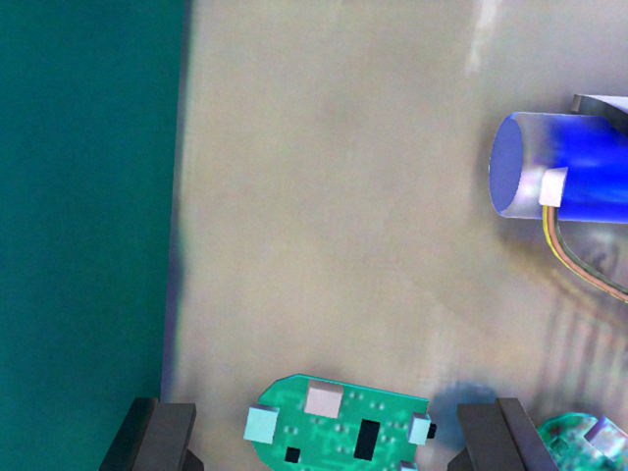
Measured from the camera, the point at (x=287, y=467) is 119 millimetres away.
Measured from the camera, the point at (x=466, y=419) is 98 millimetres away.
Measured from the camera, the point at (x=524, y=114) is 94 millimetres away.
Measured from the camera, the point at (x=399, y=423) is 118 millimetres away.
